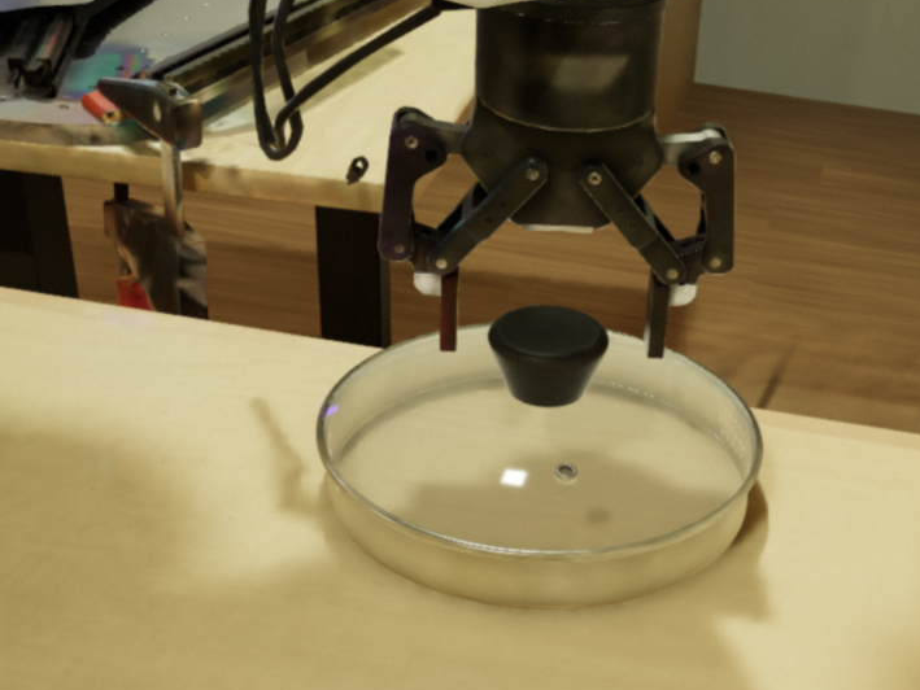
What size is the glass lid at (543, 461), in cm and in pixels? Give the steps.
True size ≈ 20.1 cm
Edges: (335, 514), (751, 410)
Size in pixels = sqrt((751 - 335)^2 + (514 - 410)^2) = 429 px
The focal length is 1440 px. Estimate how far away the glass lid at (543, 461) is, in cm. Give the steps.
Distance from the camera = focal length * true size / size in pixels = 1440 * 20.1 / 429 = 67.5 cm
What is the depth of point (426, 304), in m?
2.508
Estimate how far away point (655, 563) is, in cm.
61.4
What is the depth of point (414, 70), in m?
1.032
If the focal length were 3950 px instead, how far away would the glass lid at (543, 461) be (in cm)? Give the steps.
Distance from the camera = focal length * true size / size in pixels = 3950 * 20.1 / 429 = 185.1 cm
